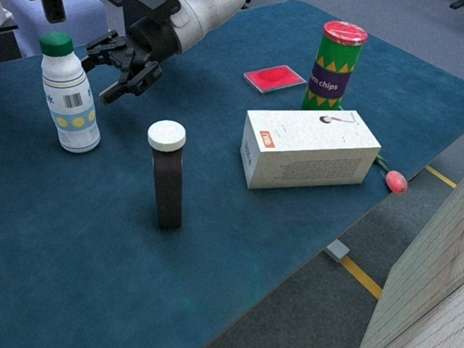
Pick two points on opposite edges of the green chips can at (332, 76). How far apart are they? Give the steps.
Physical size: about 6.9 cm
Opposite edges: (311, 70), (348, 81)
Size in the image = sqrt((348 - 311)^2 + (81 - 70)^2) = 39 px
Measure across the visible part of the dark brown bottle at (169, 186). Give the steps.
Physical size: about 3.5 cm
Opposite edges: (154, 187), (182, 186)
Size in the image = sqrt((182 - 154)^2 + (187 - 186)^2) = 28 px
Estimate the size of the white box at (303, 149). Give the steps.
Physical size: about 23.2 cm
Opposite edges: (240, 149), (379, 149)
Size in the image = 379 - 240 = 139 px
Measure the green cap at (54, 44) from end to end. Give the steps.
Physical size: about 4.1 cm
Opposite edges: (40, 47), (71, 41)
Size in the image = sqrt((71 - 40)^2 + (47 - 41)^2) = 32 px
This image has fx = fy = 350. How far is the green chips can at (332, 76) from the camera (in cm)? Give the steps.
Distance from the camera = focal length * physical size / size in the image = 350 * 6.9 / 39 = 61.9 cm
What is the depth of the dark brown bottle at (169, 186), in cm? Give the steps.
Distance from the camera = focal length * physical size / size in the image = 350 * 3.5 / 28 = 43.8 cm
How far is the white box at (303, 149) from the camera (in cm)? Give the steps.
Distance from the camera = focal length * physical size / size in the image = 350 * 23.2 / 139 = 58.4 cm
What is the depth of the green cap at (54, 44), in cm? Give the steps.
Distance from the camera = focal length * physical size / size in the image = 350 * 4.1 / 32 = 44.8 cm
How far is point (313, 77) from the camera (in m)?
0.651
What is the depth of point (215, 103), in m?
0.754
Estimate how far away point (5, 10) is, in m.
0.905
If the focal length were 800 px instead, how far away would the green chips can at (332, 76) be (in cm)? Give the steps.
Distance from the camera = focal length * physical size / size in the image = 800 * 6.9 / 39 = 141.5 cm
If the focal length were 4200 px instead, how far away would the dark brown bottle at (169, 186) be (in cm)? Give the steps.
Distance from the camera = focal length * physical size / size in the image = 4200 * 3.5 / 28 = 525.0 cm
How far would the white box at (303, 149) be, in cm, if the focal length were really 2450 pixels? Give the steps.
Distance from the camera = focal length * physical size / size in the image = 2450 * 23.2 / 139 = 408.9 cm
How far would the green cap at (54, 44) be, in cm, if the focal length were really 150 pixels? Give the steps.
Distance from the camera = focal length * physical size / size in the image = 150 * 4.1 / 32 = 19.2 cm
